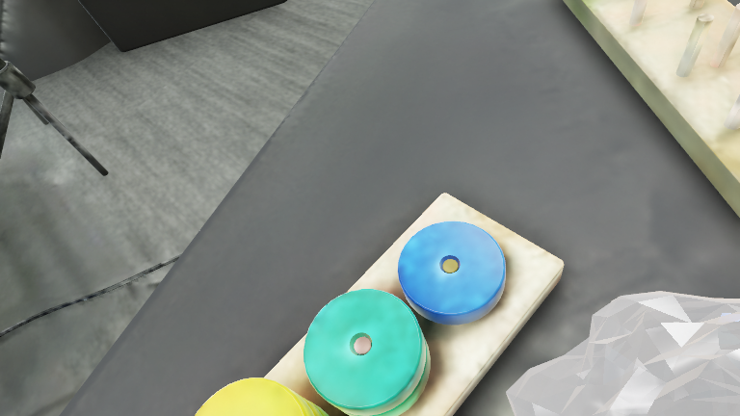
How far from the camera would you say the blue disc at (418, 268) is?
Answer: approx. 0.154 m
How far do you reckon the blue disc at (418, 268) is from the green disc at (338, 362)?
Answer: approx. 0.043 m
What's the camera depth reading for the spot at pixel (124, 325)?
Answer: approx. 0.819 m
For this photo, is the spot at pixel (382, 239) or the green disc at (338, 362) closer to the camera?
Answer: the green disc at (338, 362)
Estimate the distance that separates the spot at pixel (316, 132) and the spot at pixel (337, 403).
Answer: approx. 0.153 m
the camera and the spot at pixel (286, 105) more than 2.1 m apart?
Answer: no
